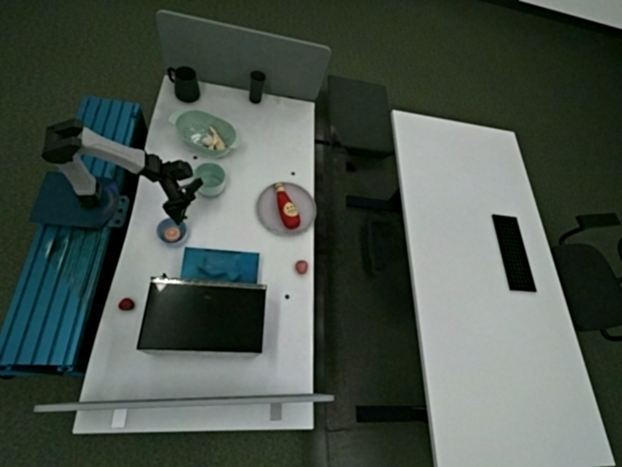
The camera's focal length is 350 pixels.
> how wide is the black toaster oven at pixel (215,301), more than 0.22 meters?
Yes
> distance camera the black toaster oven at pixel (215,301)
1.12 meters
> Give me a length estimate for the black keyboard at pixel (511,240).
0.35 meters
